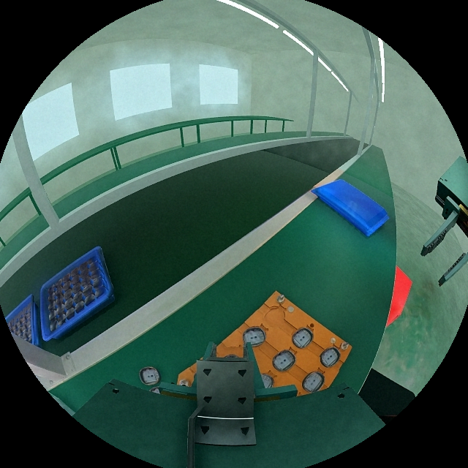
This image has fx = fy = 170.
1. Determine the left-right offset of the grey round component @ [325, 358] from the fingertips. In mm, please. Use a full sentence.
Laterally, the grey round component @ [325, 358] lies away from the gripper tips by 123 mm to the right.
2. my fingertips and the blue tray @ [102, 306], less than 100 mm apart?
No.
3. In the wrist camera's image, what's the vertical gap between the grey round component @ [325, 358] and the gripper's pointing direction? In mm, please. Use a full sentence.
In the end effector's frame, the grey round component @ [325, 358]'s up/down displacement from the approach line is 37 mm down.
4. What forward advance puts the fingertips level with the grey round component @ [325, 358]? In mm, please. Use a full sentence.
In the pointing direction, the distance still to close between the jaws and the grey round component @ [325, 358] is 10 mm.
